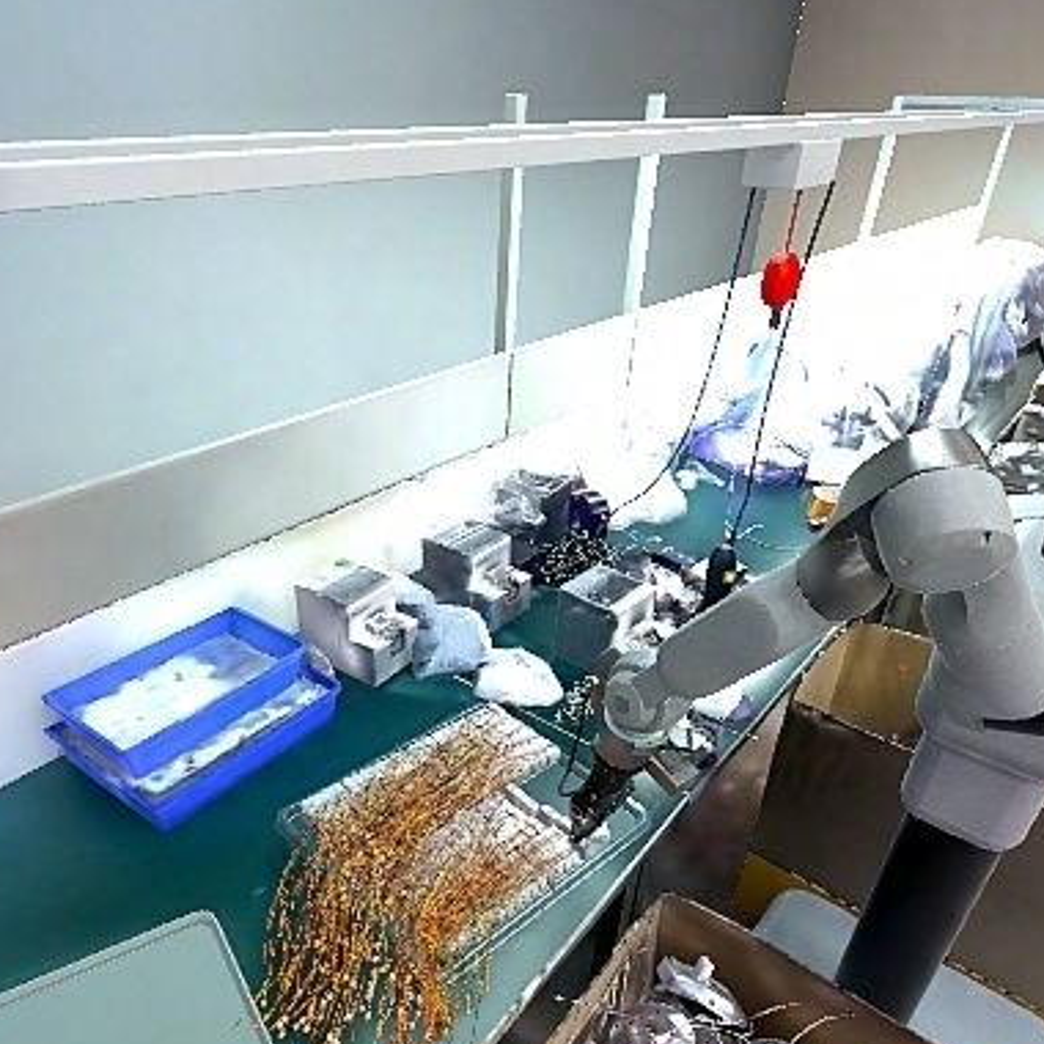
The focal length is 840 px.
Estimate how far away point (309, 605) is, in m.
1.487
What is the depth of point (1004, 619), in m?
0.711
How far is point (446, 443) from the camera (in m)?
1.750
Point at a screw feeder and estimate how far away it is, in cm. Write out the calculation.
Location: (344, 630)
Edge pixels: (324, 568), (386, 678)
Apparent size = √((386 - 324)² + (678 - 568)²) = 126 px
Real size ≈ 23.1 cm
Distance from the camera = focal length × real size / apparent size = 840 × 23.1 / 126 = 154.0 cm
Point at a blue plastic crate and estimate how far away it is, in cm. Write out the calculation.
Location: (234, 671)
Edge pixels: (88, 774), (292, 634)
Apparent size = √((292 - 88)² + (774 - 634)²) = 247 px
Real size ≈ 37.7 cm
Distance from the camera = focal length × real size / apparent size = 840 × 37.7 / 247 = 128.2 cm
